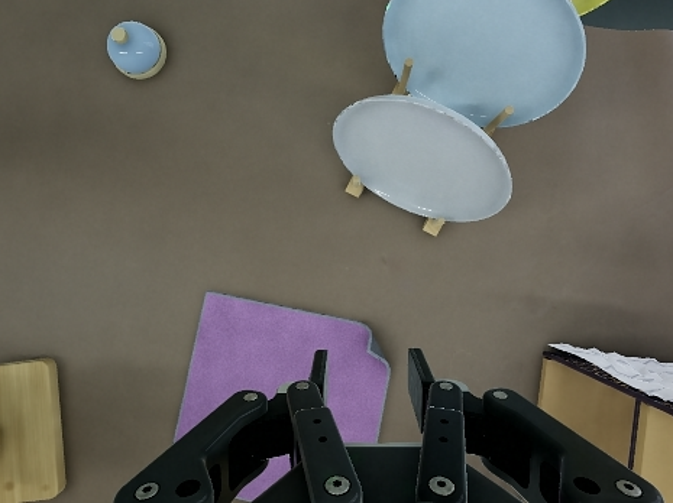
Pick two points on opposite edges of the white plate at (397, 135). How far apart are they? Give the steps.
Physical size ≈ 18.3 cm
Opposite edges: (338, 115), (509, 200)
Size in pixels = √((509 - 338)² + (200 - 115)²) = 191 px
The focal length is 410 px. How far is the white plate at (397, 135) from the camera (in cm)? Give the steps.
Distance from the camera = focal length · physical size / size in pixels = 410 · 18.3 / 191 = 39.3 cm
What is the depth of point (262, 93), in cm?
51.5
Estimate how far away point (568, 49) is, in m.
0.35
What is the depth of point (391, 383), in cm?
49.4
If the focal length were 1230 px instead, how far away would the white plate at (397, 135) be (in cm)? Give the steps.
Distance from the camera = focal length · physical size / size in pixels = 1230 · 18.3 / 191 = 117.8 cm
